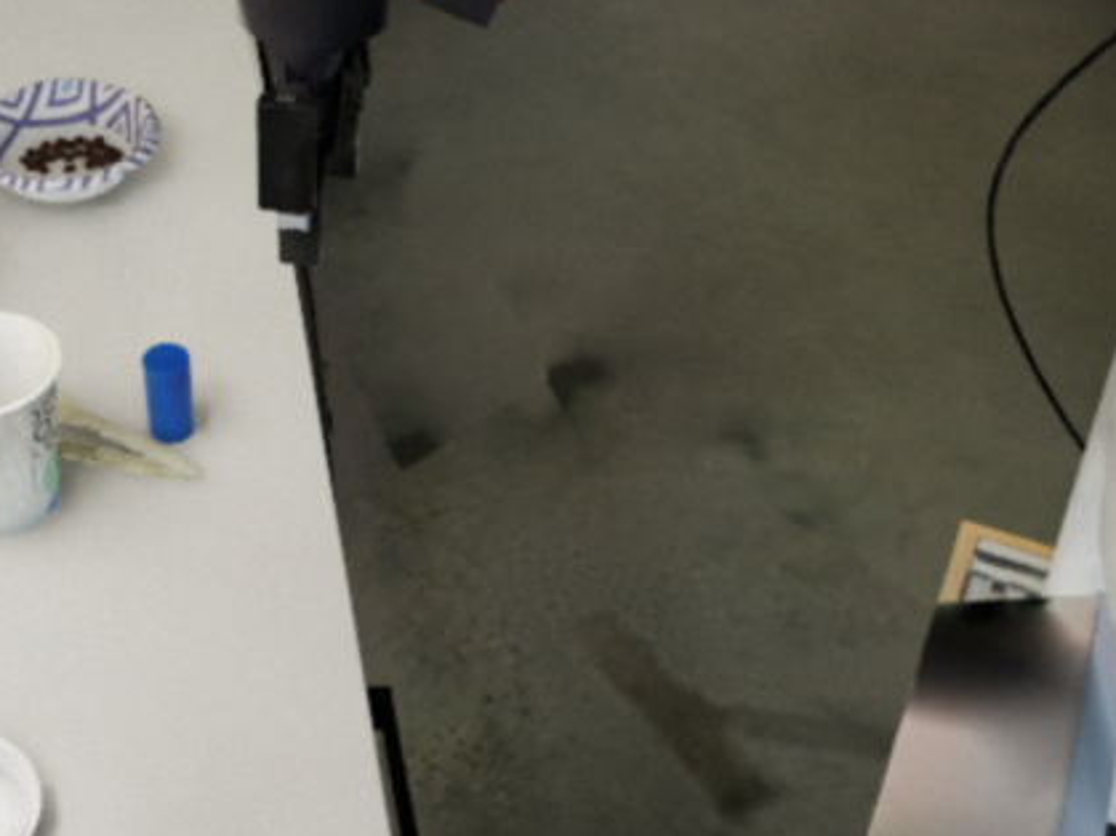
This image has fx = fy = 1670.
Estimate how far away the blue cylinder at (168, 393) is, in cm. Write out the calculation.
Actual size ≈ 6.6 cm
Edge pixels: (164, 343), (172, 444)
Size in pixels = √((172 - 164)² + (444 - 343)²) = 101 px
Distance = focal length · actual size / size in pixels = 1670 · 6.6 / 101 = 109.1 cm
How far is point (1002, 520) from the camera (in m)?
2.194
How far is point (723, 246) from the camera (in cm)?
265.7
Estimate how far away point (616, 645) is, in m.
2.043
